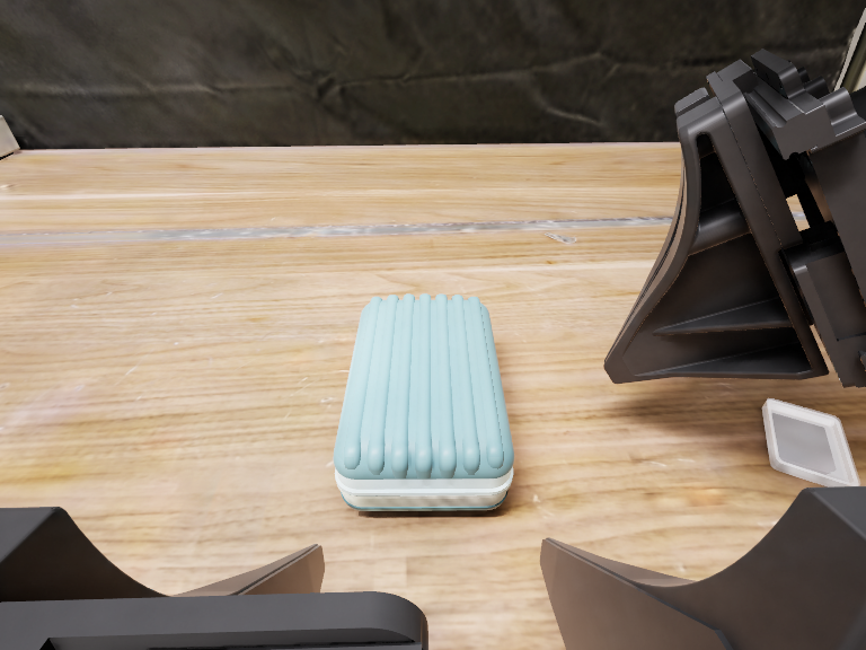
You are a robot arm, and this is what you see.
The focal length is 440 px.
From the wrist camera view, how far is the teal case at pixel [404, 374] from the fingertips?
8 cm
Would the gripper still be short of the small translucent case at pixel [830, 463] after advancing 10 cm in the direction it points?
no
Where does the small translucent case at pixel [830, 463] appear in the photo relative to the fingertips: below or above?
above
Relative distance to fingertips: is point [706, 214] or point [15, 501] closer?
point [706, 214]
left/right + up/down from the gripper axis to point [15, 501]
left 19 cm, then down 3 cm
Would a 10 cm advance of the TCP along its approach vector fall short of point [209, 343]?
yes
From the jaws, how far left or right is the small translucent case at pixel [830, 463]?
right 19 cm
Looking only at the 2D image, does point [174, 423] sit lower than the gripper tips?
no
